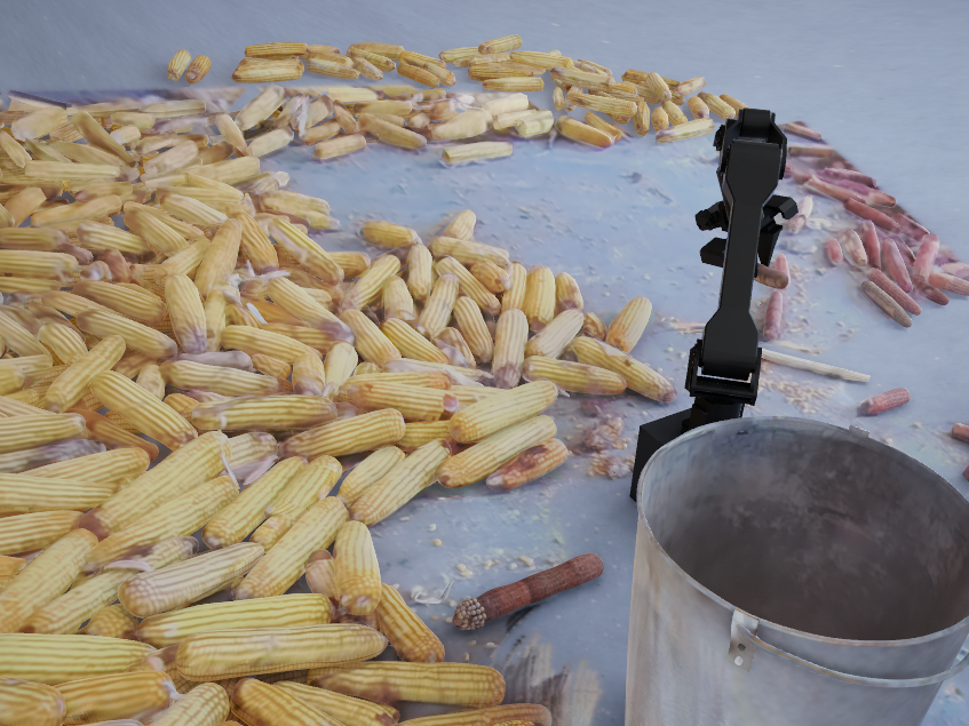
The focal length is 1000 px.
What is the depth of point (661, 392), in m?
1.63
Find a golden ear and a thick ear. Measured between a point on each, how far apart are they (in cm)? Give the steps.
Golden ear: at (436, 685), depth ≈ 108.0 cm
Thick ear: at (208, 659), depth ≈ 104.8 cm
Offset in the image plane ≈ 23.9 cm
Depth offset = 108.0 - 104.8 = 3.2 cm
Distance = √(offset in the image plane² + depth offset²) = √(23.9² + 3.2²) = 24.1 cm
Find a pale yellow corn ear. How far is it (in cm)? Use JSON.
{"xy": [206, 573], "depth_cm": 119.6}
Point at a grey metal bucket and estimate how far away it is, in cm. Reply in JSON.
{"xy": [840, 636], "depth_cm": 106.8}
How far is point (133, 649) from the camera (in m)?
1.11
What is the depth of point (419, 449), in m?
1.43
